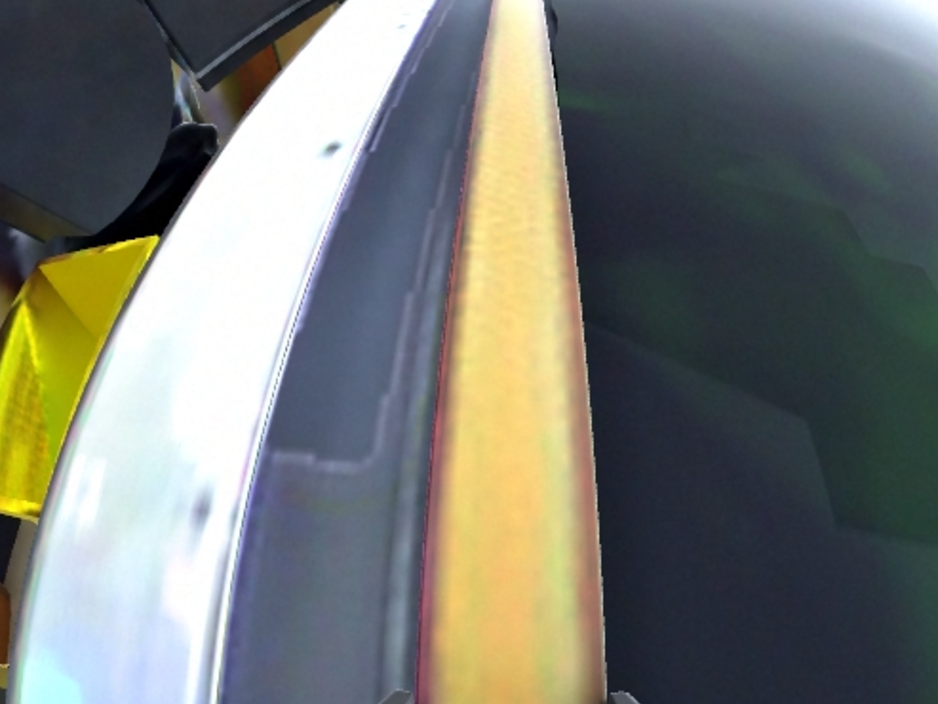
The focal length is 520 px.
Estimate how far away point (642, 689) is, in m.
0.110
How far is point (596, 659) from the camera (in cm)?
7.8
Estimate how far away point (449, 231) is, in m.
0.213
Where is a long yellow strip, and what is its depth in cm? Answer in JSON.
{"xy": [535, 467], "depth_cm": 9.9}
